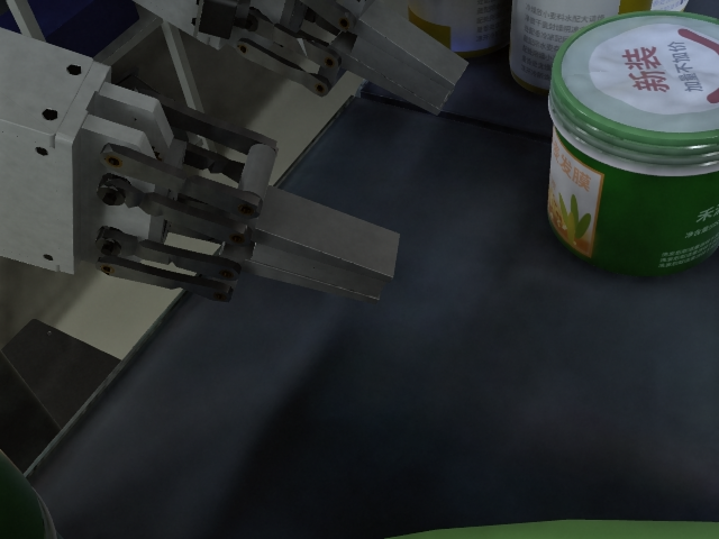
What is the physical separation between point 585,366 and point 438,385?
0.222 ft

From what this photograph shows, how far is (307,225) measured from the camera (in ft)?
1.008

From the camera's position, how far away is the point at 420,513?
313 millimetres

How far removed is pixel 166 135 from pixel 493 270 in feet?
0.603

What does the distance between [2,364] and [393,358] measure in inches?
28.60

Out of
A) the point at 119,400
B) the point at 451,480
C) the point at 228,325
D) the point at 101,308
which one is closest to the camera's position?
the point at 451,480

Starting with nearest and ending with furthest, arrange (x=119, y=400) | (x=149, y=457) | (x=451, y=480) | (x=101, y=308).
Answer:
(x=451, y=480)
(x=149, y=457)
(x=119, y=400)
(x=101, y=308)

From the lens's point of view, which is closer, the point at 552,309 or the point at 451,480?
the point at 451,480

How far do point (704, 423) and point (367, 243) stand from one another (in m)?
0.162

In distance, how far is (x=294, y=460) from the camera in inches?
13.20

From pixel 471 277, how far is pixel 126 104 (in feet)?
0.636

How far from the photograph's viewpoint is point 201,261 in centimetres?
31.2

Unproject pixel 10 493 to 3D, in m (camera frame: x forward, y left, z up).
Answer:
(0.205, 0.093, -0.060)

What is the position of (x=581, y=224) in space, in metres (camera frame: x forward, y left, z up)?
(0.374, -0.108, 0.022)

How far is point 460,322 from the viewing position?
0.375 metres

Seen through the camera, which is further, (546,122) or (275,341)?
(546,122)

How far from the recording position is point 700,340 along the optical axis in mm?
354

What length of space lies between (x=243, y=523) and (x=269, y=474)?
0.023m

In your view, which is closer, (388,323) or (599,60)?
(599,60)

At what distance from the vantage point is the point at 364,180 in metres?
0.452

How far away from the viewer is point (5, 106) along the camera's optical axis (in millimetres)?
258

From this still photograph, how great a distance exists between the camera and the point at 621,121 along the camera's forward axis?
32.1cm

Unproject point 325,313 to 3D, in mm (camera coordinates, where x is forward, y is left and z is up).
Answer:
(388, 17, -22)
